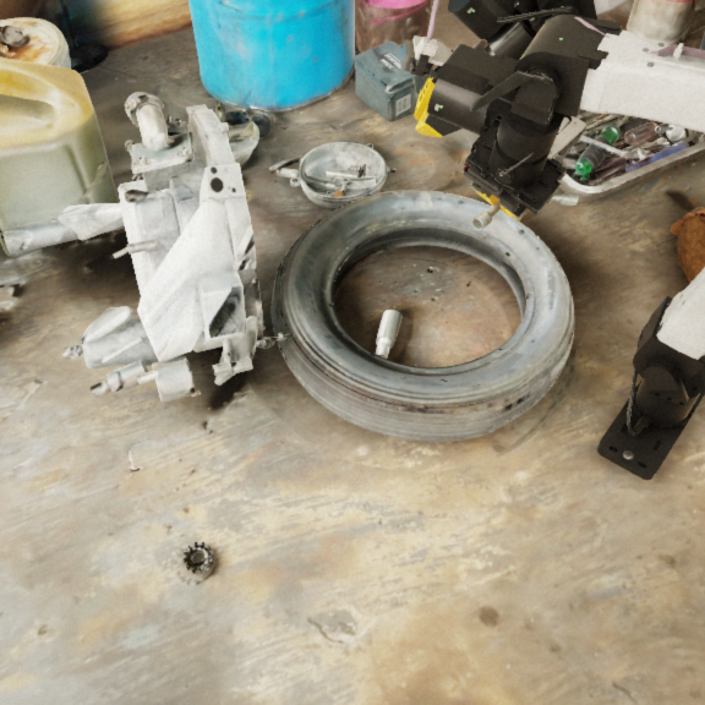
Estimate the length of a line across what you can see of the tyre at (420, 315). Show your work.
True size ≈ 37.6 cm
Edge pixels: (272, 315), (573, 315)
Apparent size = 573 - 272 = 301 px
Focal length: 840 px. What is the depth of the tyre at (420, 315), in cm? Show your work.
Distance = focal length * true size / apparent size = 840 * 37.6 / 301 = 104.9 cm
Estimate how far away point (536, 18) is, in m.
1.073
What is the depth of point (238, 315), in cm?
98.4
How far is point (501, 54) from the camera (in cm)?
111.2
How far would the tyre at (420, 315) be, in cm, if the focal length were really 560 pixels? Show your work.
Distance = focal length * true size / apparent size = 560 * 37.6 / 301 = 70.0 cm
